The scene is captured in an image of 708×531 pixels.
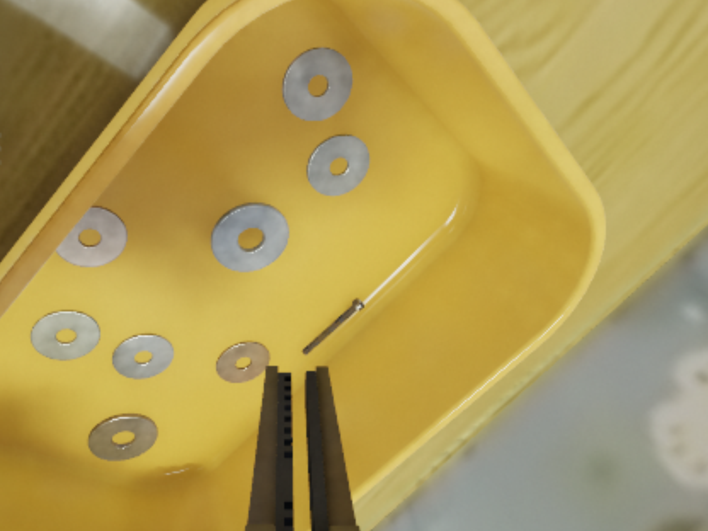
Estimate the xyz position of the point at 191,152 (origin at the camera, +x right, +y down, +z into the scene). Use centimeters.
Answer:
(-5.4, -3.8, 17.6)

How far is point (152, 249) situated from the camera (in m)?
0.19

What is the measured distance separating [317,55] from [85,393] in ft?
0.54

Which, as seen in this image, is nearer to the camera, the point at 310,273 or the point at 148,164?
the point at 148,164

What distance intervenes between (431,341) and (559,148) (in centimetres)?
10.0

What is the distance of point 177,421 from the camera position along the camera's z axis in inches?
9.79

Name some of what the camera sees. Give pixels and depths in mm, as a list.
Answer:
- silver washer (308,106): 183 mm

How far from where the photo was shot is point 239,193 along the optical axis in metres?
0.19

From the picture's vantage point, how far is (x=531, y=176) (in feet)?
0.61

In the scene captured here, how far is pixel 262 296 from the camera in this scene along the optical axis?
0.23 meters

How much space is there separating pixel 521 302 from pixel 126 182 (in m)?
0.15

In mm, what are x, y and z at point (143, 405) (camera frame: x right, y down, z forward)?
(-93, 62, 235)

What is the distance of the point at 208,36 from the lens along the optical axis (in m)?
0.10

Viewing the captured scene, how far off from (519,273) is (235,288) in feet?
0.36

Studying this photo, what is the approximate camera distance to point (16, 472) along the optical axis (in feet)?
0.70

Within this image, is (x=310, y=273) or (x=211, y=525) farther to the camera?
(x=211, y=525)

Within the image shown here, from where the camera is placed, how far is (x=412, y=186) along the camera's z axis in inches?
8.75

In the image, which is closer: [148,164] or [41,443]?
[148,164]
